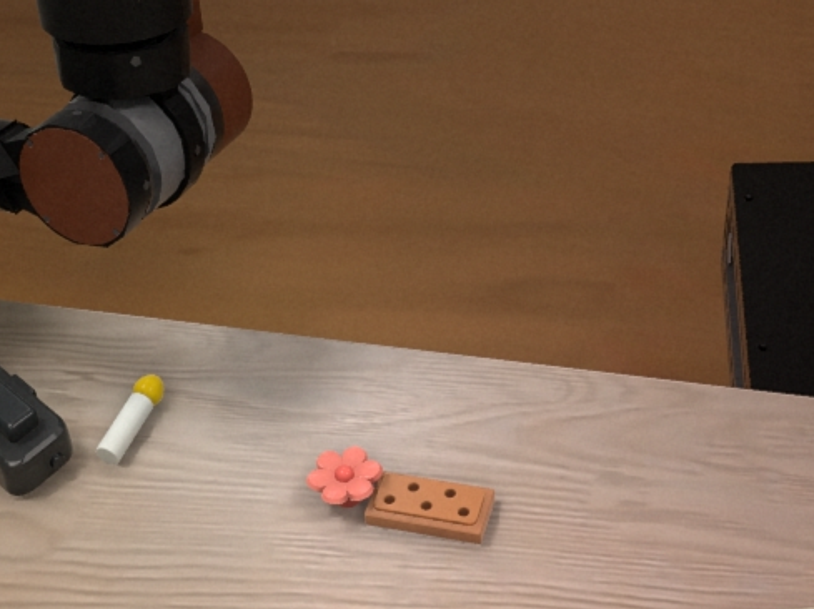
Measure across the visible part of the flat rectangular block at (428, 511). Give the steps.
Actual span ≈ 3.1 cm
Opposite edges: (425, 534), (434, 479)
Apparent span = √((434 - 425)² + (534 - 479)²) = 56 px
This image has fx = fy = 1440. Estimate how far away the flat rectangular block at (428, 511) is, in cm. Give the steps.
Distance from the camera = focal length · actual span / apparent span = 1440 · 3.1 / 56 = 79.7 cm
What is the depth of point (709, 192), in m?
2.082
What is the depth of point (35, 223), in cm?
218.3
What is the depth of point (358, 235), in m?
2.093
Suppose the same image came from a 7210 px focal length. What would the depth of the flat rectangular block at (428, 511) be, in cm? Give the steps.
Distance from the camera = focal length · actual span / apparent span = 7210 · 3.1 / 56 = 399.1 cm
